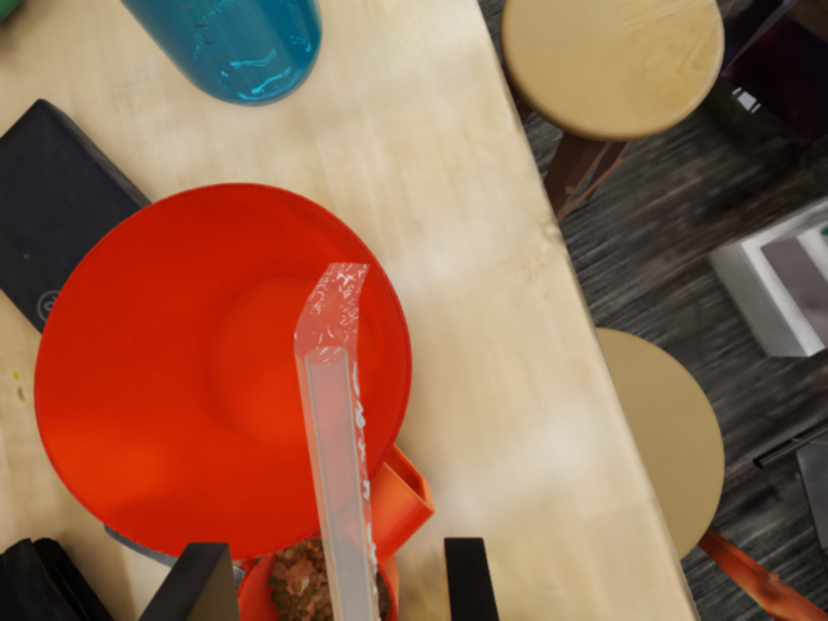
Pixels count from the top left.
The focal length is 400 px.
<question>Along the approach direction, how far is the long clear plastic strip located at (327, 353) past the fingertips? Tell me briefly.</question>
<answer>Around 3.6 centimeters to go.</answer>
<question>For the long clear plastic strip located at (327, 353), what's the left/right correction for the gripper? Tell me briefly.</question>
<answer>Should be 0.9 centimeters to the left.</answer>
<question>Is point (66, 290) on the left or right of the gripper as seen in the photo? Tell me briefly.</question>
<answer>Left, judging by the image.</answer>
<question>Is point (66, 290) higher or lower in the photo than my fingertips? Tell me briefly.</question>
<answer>In the photo, point (66, 290) appears higher than the fingertips.</answer>
